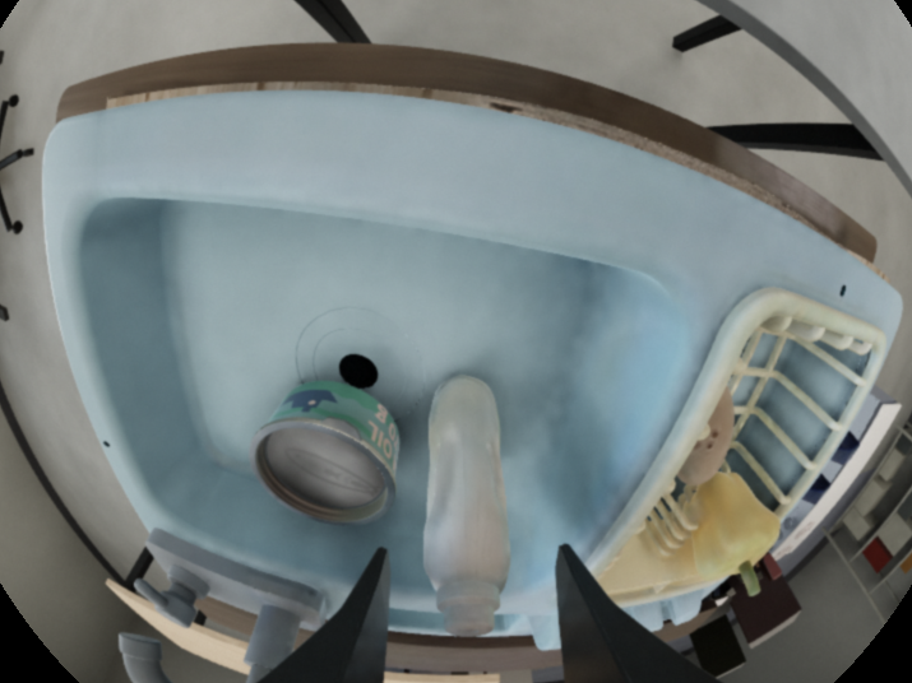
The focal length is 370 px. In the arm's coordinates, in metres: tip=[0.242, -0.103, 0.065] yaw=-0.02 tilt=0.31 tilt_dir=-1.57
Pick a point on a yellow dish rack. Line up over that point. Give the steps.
Yellow dish rack: at (646, 552)
Where the gripper would land: (467, 416)
Offset right in the image: about 0.101 m
Offset up in the image: about -0.079 m
Image right, in the arm's axes = (cos(yaw), sin(yaw)) = (cos(-0.02), sin(-0.02)) = (1.000, -0.020)
Image up, in the arm's axes = (-sin(yaw), cos(yaw)) = (0.020, 1.000)
Move = offset right * image right + offset up * image up = 0.101 * (1.000, -0.020) + (-0.079) * (0.020, 1.000) = (0.099, -0.081) m
Target = tip + move = (0.242, -0.103) + (0.099, -0.081) = (0.341, -0.184) m
Distance to move = sqrt(0.099^2 + (-0.081)^2) = 0.128 m
Lined up before the move (within 0.02 m)? 0.128 >= 0.02, so no
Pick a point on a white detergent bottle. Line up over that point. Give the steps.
White detergent bottle: at (466, 442)
Where the gripper would land: (467, 416)
Offset right in the image: about -0.002 m
Offset up in the image: about 0.025 m (measured parallel to the ground, though from here the point appears below the landing spot)
Image right, in the arm's axes = (cos(yaw), sin(yaw)) = (cos(-0.02), sin(-0.02)) = (1.000, -0.020)
Image up, in the arm's axes = (-sin(yaw), cos(yaw)) = (0.020, 1.000)
Move = offset right * image right + offset up * image up = -0.002 * (1.000, -0.020) + 0.025 * (0.020, 1.000) = (-0.002, 0.025) m
Target = tip + move = (0.242, -0.103) + (-0.002, 0.025) = (0.240, -0.078) m
Distance to move = sqrt((-0.002)^2 + 0.025^2) = 0.025 m
Lined up before the move (within 0.02 m)? 0.025 >= 0.02, so no
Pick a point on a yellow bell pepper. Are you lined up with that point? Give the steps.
Yellow bell pepper: at (736, 517)
Where the gripper would land: (467, 416)
Offset right in the image: about 0.131 m
Offset up in the image: about -0.035 m
Image right, in the arm's axes = (cos(yaw), sin(yaw)) = (cos(-0.02), sin(-0.02)) = (1.000, -0.020)
Image up, in the arm's axes = (-sin(yaw), cos(yaw)) = (0.020, 1.000)
Move = offset right * image right + offset up * image up = 0.131 * (1.000, -0.020) + (-0.035) * (0.020, 1.000) = (0.130, -0.038) m
Target = tip + move = (0.242, -0.103) + (0.130, -0.038) = (0.372, -0.141) m
Distance to move = sqrt(0.130^2 + (-0.038)^2) = 0.135 m
Lined up (within 0.02 m)? 0.135 >= 0.02, so no
